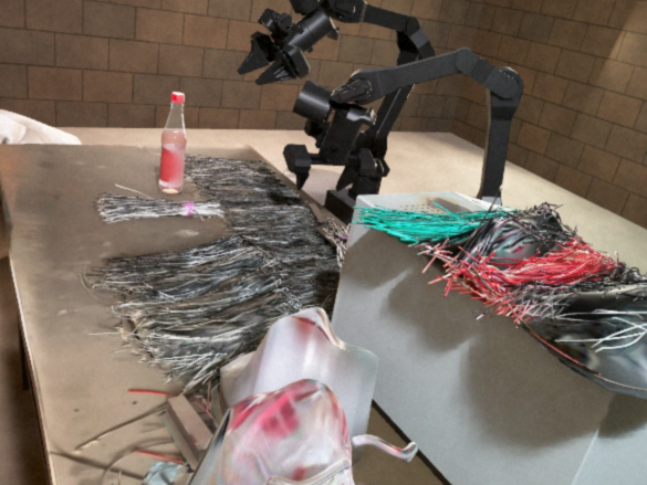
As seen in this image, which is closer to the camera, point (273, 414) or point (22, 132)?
point (273, 414)

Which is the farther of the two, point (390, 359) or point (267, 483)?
point (390, 359)

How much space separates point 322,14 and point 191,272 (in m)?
0.60

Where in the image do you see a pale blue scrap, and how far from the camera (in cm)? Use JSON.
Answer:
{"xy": [165, 476], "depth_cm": 61.1}

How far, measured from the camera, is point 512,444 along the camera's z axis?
0.57 m

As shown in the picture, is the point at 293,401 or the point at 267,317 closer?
the point at 293,401

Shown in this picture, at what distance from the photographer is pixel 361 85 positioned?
103.9 centimetres

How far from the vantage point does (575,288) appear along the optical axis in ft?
1.81

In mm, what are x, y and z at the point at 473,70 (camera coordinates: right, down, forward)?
(261, -300, 1020)

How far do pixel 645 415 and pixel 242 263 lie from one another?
633 millimetres

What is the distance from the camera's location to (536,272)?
600 mm

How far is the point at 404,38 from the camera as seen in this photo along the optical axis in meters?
1.40

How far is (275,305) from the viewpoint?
0.89 m

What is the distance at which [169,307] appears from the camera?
855 millimetres

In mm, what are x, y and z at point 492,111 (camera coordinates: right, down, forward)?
(300, -233, 1040)

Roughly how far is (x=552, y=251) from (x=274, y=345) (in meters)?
0.33

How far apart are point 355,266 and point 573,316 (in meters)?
0.31

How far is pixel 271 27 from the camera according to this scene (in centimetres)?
115.9
